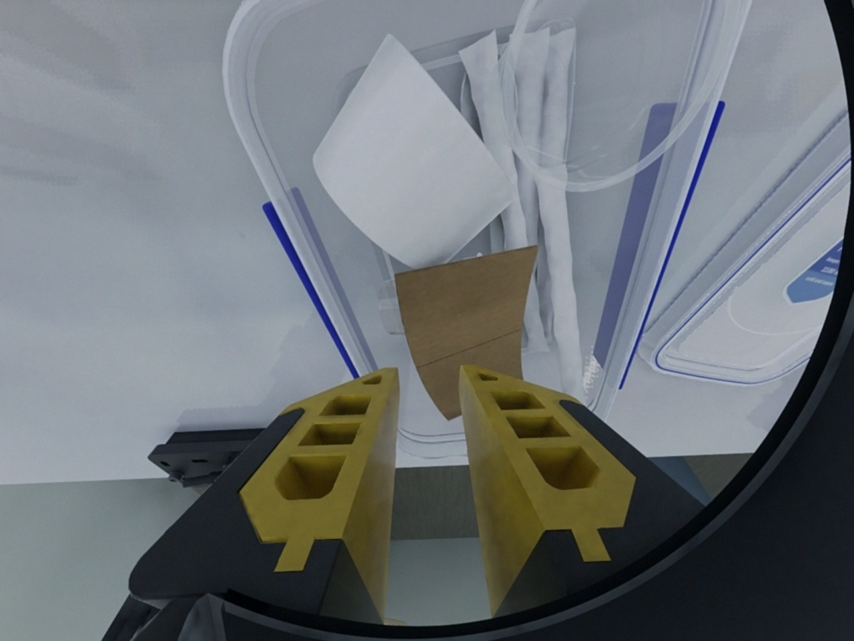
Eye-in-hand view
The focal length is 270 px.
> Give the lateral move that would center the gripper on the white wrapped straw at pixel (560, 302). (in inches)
Right: 2.6 inches.
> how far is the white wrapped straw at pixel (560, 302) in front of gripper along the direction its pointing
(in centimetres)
4.1 centimetres.
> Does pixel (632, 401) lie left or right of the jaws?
Right.
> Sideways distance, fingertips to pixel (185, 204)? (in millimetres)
Left: 124 millimetres.
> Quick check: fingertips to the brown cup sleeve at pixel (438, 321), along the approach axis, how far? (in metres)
0.025 metres.
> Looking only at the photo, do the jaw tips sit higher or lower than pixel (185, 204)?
Lower.
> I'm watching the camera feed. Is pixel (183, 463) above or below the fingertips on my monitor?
Below.
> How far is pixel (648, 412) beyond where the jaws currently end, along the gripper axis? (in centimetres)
9.0 centimetres.
